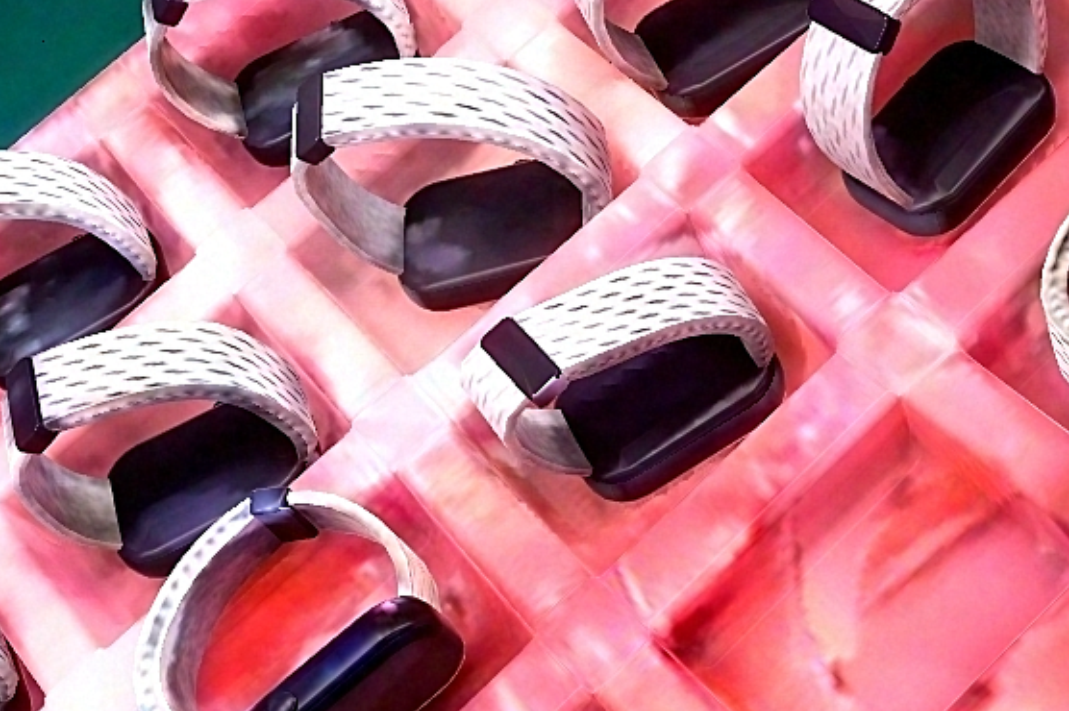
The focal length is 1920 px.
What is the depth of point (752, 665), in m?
0.40
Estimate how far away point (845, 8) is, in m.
0.42
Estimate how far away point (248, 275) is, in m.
0.47
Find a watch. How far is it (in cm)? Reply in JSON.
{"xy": [681, 343], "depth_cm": 45.0}
